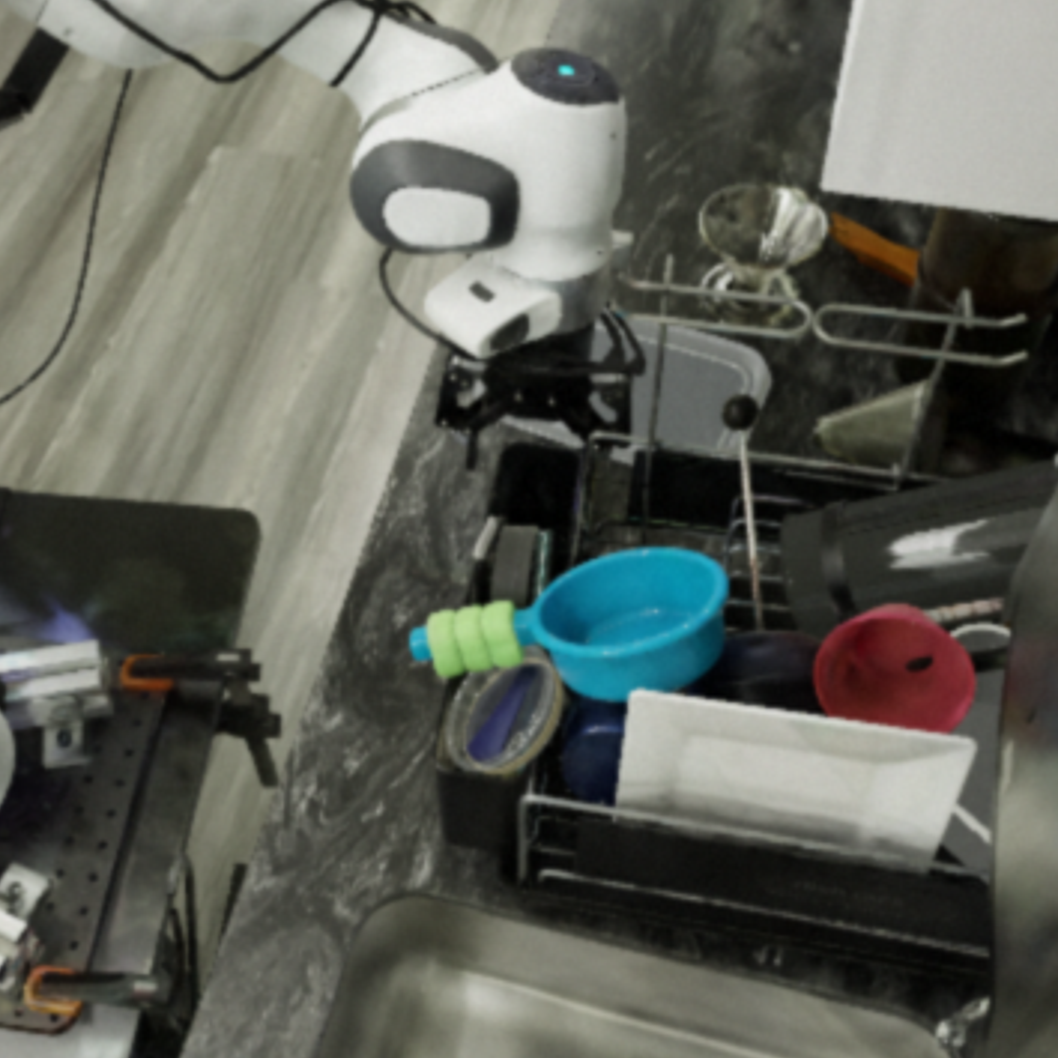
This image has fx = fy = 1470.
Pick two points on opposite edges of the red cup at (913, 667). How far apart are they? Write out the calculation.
Actual size ≈ 8.1 cm
Opposite edges: (819, 654), (973, 676)
Size in the image = √((973 - 819)² + (676 - 654)²) = 156 px
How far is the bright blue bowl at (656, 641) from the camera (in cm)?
87.2
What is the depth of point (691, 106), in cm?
147.0
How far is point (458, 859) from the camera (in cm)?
102.0
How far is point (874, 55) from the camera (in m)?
0.653
